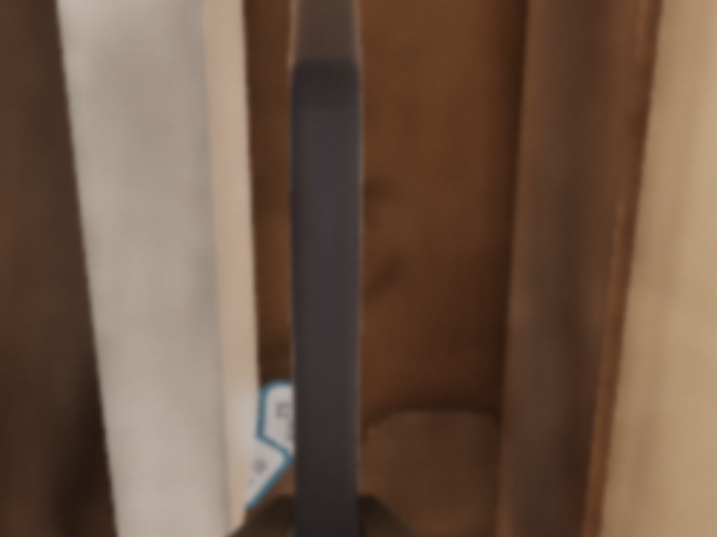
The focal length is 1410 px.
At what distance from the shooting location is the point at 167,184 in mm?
244

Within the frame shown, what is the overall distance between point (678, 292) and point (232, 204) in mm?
129

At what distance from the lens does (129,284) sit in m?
0.254

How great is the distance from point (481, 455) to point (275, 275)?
0.071 metres

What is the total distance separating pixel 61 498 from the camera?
287 mm

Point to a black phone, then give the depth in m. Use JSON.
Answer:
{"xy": [335, 438], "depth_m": 0.165}

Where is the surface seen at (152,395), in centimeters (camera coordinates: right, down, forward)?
(-3.9, 2.4, 26.6)

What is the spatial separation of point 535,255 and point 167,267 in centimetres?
7.1

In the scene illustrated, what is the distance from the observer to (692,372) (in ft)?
0.569

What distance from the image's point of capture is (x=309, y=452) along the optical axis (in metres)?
0.166

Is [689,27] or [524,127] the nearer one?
[689,27]

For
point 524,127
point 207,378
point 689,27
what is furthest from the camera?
point 524,127

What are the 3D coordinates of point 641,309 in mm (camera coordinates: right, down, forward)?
(35, 5, 176)

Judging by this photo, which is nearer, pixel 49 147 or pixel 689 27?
pixel 689 27

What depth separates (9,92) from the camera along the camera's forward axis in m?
0.246

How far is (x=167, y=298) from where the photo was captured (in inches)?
10.05

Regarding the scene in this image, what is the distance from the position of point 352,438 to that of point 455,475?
196mm

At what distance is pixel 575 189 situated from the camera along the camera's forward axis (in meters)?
0.214
